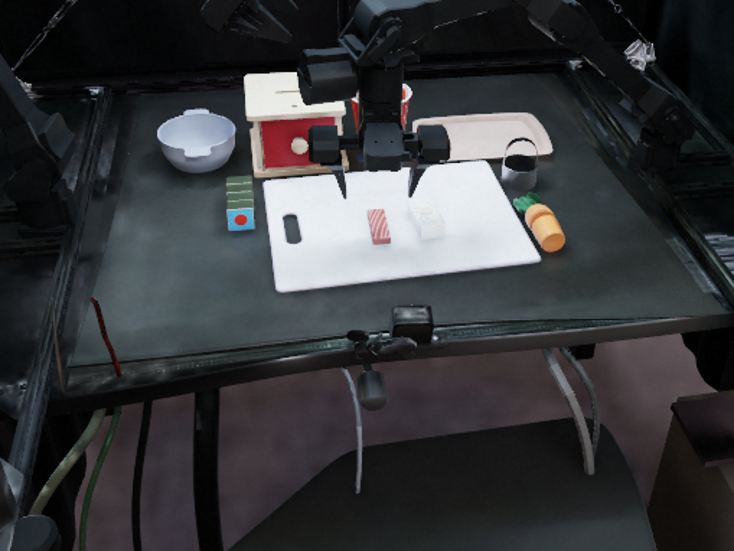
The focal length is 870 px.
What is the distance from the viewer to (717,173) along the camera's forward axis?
1377 millimetres

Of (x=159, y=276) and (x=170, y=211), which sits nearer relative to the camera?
(x=159, y=276)

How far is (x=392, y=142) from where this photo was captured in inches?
42.97

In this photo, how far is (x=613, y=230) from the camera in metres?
1.25

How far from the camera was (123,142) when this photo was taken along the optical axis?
1.47m

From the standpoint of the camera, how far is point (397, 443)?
1227 mm

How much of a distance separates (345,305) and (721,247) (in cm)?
54.9

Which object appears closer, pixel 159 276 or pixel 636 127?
pixel 159 276

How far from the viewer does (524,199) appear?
50.83 inches

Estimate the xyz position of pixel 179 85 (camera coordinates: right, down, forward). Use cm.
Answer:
(-34.0, -34.6, 160.5)

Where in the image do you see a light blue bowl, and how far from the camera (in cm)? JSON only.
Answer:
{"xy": [195, 133], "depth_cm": 144.7}

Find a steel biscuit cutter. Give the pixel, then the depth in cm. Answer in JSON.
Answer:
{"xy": [519, 165], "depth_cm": 137.3}

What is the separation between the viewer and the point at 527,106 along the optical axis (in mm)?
1568

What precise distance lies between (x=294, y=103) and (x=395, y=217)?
245mm

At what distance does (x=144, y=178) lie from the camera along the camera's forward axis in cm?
137.7

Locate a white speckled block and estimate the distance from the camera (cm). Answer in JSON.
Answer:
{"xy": [434, 224], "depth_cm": 121.6}

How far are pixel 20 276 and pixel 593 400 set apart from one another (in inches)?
30.05

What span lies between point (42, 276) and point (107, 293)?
10.1cm

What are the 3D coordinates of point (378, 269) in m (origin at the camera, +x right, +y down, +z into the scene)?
(0.016, -0.009, 1.174)

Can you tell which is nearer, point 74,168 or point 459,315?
point 459,315
